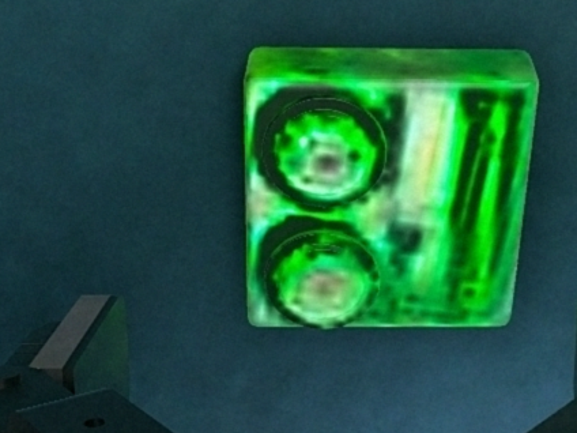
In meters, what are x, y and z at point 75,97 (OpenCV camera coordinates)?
(-0.049, -0.027, 0.264)

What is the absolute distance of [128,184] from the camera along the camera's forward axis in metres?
0.27

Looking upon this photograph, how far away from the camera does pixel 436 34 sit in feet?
0.82

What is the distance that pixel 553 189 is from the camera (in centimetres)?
26.9

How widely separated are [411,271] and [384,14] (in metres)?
0.06

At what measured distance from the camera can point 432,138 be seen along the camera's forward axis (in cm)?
24.3

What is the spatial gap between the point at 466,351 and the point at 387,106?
0.08 metres

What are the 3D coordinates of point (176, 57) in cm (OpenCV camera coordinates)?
(-2.5, -3.6, 25.7)

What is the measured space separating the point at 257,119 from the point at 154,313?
0.07m

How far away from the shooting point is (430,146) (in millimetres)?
244

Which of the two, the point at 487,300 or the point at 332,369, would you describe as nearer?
the point at 487,300

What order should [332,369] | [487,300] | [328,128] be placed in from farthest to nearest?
1. [332,369]
2. [487,300]
3. [328,128]

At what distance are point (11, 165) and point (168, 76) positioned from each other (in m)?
0.04

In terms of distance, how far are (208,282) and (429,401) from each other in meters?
0.07

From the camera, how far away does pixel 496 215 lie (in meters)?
0.25

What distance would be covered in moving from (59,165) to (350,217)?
2.82 inches

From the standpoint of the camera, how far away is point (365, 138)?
0.24 metres

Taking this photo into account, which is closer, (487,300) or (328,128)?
(328,128)

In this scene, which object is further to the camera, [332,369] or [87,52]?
[332,369]

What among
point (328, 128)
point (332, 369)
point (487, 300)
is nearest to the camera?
point (328, 128)

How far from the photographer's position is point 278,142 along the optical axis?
244 millimetres

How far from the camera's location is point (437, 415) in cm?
30.6

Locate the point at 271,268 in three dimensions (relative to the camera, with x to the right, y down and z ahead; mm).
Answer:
(-4, 12, 261)
